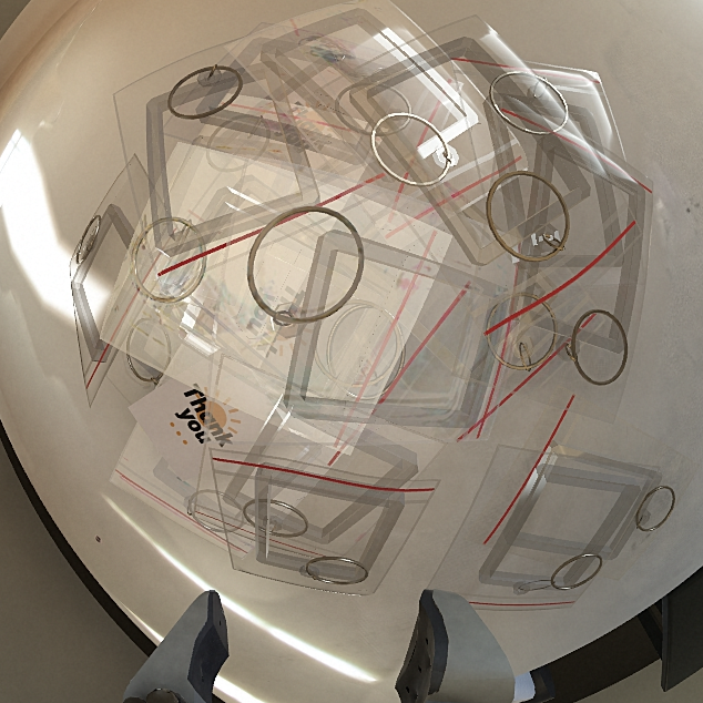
Q: quick q: the spot at pixel (x=151, y=398) under 9 centimeters from the cam?
A: Yes B: No
A: B
Q: Estimate how far from the lens the bagged keychain at (x=347, y=554) is.
A: 19 centimeters B: 11 centimeters
A: B
Q: Please compute the straight-line distance between the spot at pixel (x=641, y=629) and the bagged keychain at (x=347, y=554).
A: 120 centimeters B: 53 centimeters C: 80 centimeters D: 182 centimeters
A: D
Q: how far the spot at pixel (x=427, y=593) from the spot at pixel (x=151, y=398)
A: 7 centimeters B: 4 centimeters C: 17 centimeters D: 11 centimeters
A: D
Q: Please determine whether the spot at pixel (x=547, y=681) is closer to the camera than the spot at pixel (x=427, y=593).
A: No B: Yes
A: A
Q: Camera distance of the spot at pixel (x=173, y=644)?
A: 9 centimeters B: 7 centimeters C: 5 centimeters
A: B
